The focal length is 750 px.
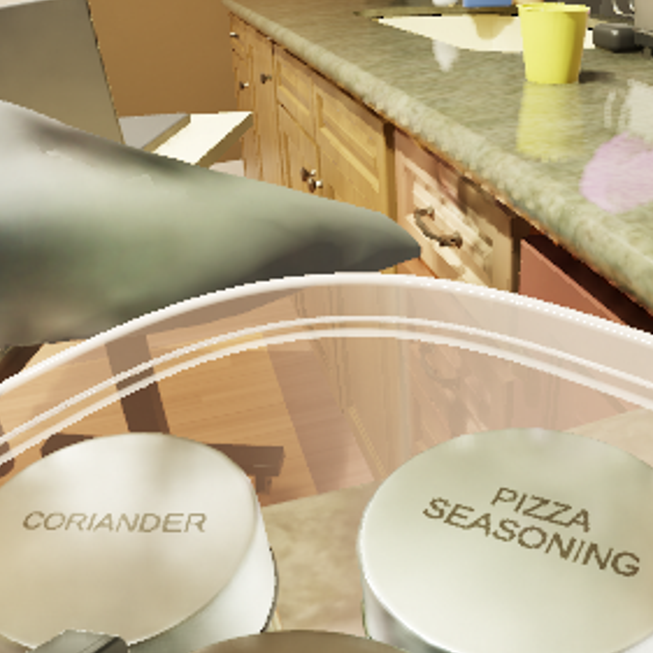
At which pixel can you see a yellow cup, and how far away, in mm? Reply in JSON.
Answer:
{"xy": [558, 24], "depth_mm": 730}

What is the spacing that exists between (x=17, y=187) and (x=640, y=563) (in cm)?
57.8

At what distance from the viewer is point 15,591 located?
8.7 cm

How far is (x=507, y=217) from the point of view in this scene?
586mm

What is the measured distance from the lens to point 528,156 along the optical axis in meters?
0.532

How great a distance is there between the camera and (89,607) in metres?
0.084

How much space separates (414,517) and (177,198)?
50.8 centimetres

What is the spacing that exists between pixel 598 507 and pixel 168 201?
1.698 feet

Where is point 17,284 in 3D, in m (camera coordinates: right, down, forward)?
(-0.247, -0.031, 0.563)

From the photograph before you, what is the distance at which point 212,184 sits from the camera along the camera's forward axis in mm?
588

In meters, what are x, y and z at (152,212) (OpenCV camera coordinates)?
(-0.136, -0.086, 0.564)

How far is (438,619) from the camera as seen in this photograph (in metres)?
0.078

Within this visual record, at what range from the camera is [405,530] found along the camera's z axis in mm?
91

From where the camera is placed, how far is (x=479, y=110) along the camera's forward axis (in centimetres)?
67.2
